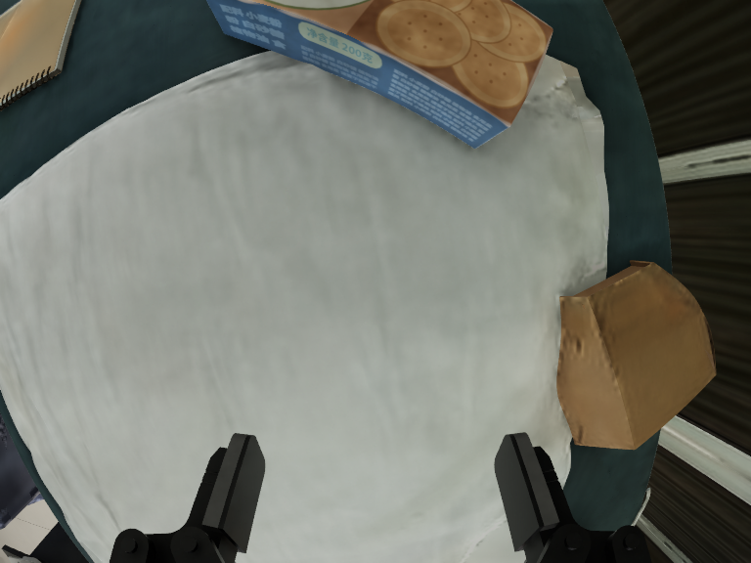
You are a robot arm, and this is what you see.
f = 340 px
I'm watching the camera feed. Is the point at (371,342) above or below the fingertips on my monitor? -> above
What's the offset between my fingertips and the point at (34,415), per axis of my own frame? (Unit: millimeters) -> left 330 mm, down 101 mm, forward 38 mm
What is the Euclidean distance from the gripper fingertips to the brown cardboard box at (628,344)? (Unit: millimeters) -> around 194 mm
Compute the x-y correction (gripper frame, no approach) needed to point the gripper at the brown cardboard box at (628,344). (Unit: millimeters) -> right 176 mm, down 26 mm
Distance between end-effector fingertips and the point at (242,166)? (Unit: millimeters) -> around 173 mm
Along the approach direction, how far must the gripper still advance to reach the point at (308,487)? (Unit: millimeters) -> around 53 mm
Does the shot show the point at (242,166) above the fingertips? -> yes
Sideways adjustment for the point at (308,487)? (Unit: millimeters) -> left 52 mm
